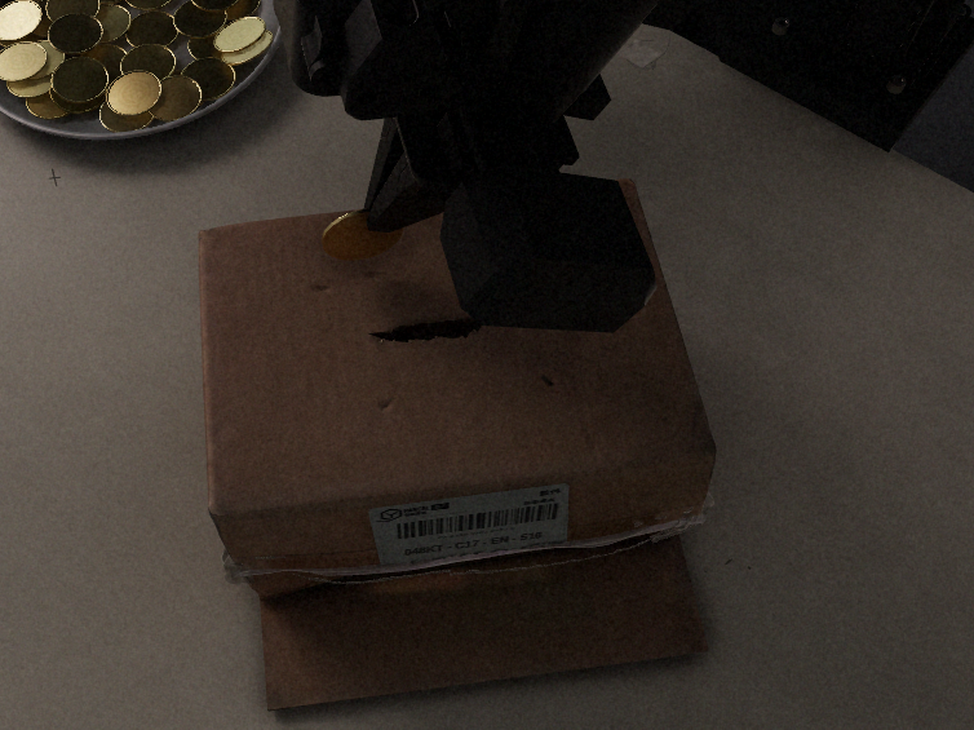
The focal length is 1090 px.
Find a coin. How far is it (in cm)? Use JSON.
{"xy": [76, 34], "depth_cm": 66.5}
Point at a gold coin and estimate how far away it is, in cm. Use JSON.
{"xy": [344, 242], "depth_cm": 43.7}
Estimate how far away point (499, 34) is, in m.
0.31
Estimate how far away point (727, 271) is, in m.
0.58
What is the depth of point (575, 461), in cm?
41.2
